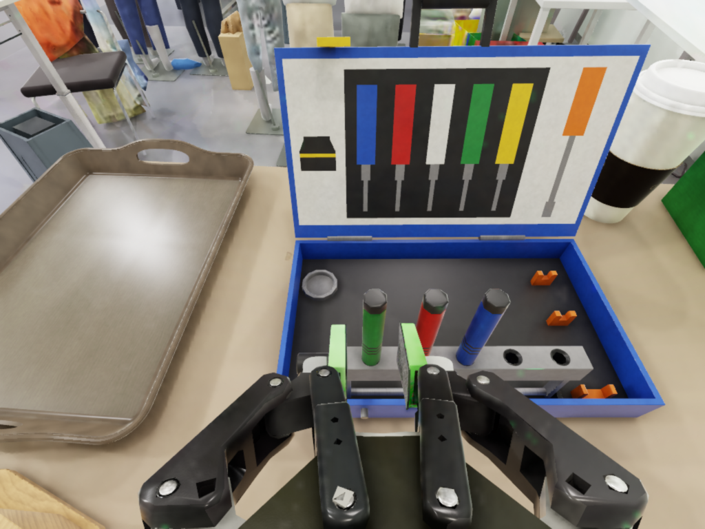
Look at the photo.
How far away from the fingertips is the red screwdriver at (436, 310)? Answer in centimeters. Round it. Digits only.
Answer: 4
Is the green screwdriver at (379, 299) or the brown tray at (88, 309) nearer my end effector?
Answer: green screwdriver
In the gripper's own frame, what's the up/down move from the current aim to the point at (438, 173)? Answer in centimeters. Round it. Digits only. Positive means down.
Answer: -7
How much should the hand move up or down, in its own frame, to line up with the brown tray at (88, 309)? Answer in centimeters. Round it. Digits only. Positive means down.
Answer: 7
